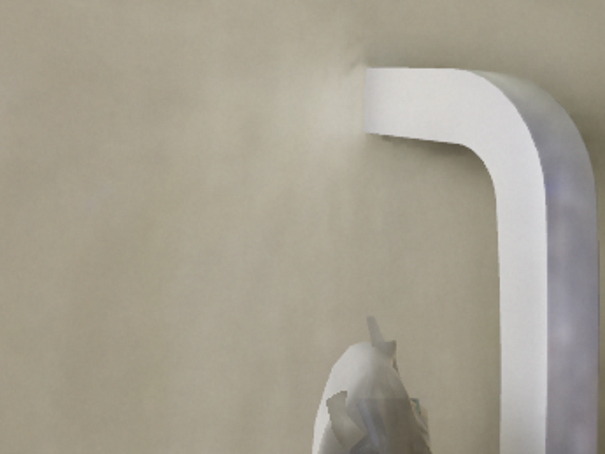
Estimate the true distance between the spot at (x=207, y=451) and the spot at (x=218, y=167). Answer in centimeters.
=> 3.2 centimeters
the depth at the spot at (x=551, y=237)? Answer in centimeters.
=> 16.9 centimeters
The spot at (x=39, y=118) and the spot at (x=448, y=451): which is further from the camera?
=> The spot at (x=448, y=451)
If I'm looking through this camera, how far away is the spot at (x=55, y=58)? Answer in centimeters.
=> 16.7 centimeters
depth from camera for the spot at (x=207, y=451)
Answer in centimeters.
=> 18.1 centimeters
how about the spot at (x=218, y=167), is it farther than 30 centimeters from the camera
Return a boolean.
=> False
